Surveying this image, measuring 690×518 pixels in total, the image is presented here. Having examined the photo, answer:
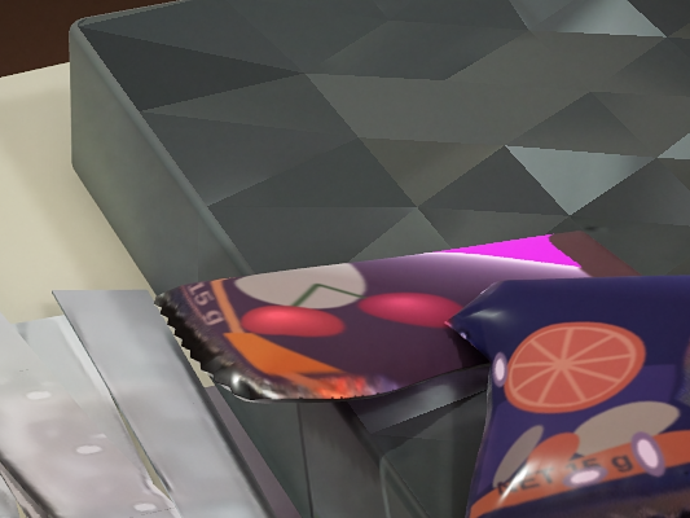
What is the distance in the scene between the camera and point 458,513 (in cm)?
47.5

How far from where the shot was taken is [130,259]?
61.4 cm

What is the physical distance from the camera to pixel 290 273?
1.669 ft

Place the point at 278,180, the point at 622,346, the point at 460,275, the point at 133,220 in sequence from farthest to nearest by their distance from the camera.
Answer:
the point at 133,220
the point at 278,180
the point at 460,275
the point at 622,346

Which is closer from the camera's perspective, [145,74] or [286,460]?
[286,460]

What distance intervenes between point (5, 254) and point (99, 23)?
5.6 cm

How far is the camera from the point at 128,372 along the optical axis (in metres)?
0.569

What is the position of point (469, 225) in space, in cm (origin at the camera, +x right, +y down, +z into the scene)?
(2.5, -0.7, 55.1)

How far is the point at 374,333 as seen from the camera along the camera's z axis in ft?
1.626

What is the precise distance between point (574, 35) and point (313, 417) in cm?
13.8

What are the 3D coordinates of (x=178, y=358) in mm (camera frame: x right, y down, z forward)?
(-35, 21, 577)

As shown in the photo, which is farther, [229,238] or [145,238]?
[145,238]

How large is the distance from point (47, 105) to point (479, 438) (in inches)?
8.45

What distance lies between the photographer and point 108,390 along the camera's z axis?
0.567 m

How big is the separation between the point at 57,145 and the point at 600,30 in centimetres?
13.3

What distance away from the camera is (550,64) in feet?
1.983

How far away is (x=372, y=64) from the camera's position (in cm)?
60.7
